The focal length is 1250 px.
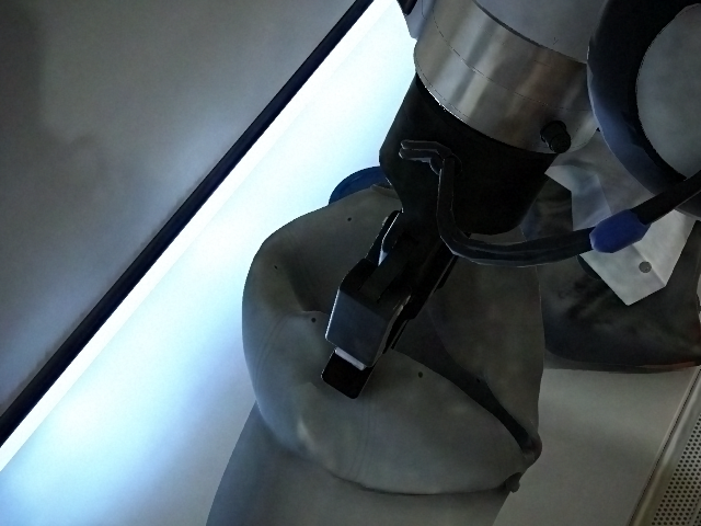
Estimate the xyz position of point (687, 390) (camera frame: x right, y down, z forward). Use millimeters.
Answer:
(266, 101, 985)

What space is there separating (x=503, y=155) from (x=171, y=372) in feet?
1.75

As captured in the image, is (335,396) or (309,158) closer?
(335,396)

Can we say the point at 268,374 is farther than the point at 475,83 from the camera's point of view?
Yes

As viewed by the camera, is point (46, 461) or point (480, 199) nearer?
point (480, 199)

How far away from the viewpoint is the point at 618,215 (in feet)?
1.34

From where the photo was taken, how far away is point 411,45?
1244mm

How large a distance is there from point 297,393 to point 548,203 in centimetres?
38.4

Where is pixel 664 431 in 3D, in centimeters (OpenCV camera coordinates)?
(24.2, 12.9, 96.1)

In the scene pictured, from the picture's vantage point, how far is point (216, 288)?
3.466ft

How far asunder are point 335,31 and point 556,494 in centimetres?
49.7

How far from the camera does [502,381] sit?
2.112 feet

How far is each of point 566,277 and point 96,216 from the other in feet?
1.17

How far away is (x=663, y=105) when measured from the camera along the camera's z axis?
38.9cm

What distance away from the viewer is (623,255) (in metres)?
0.50

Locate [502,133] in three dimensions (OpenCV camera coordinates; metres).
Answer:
(0.063, -0.054, 0.519)

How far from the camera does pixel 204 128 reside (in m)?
1.03

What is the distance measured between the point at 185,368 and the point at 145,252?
0.330 feet

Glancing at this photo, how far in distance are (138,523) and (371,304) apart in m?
0.44

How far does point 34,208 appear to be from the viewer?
0.86 m

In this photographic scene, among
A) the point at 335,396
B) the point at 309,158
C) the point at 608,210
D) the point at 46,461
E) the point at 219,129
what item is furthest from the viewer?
the point at 309,158

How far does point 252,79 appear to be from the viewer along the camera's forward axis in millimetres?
1078

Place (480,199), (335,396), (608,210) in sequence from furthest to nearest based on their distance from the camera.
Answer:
(335,396) > (480,199) > (608,210)
